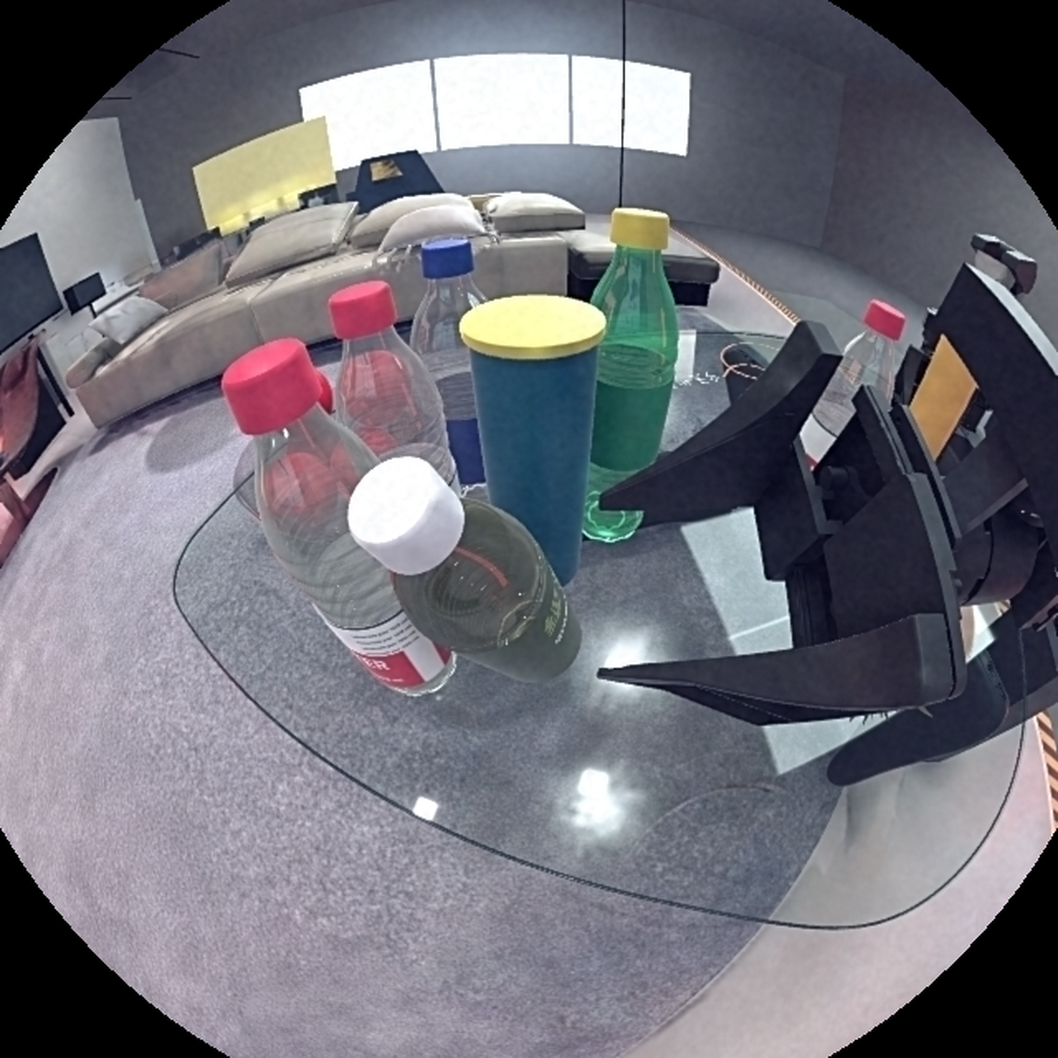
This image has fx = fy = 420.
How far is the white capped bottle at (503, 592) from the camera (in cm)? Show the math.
Physical span ≈ 5.6 cm
Edges: (449, 651), (542, 551)
Span in the image = √((542 - 449)² + (651 - 551)²) = 137 px
Distance = focal length × physical span / span in the image = 420 × 5.6 / 137 = 17.2 cm
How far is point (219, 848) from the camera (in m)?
0.417
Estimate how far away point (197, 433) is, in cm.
120.2
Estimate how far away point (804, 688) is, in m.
0.092
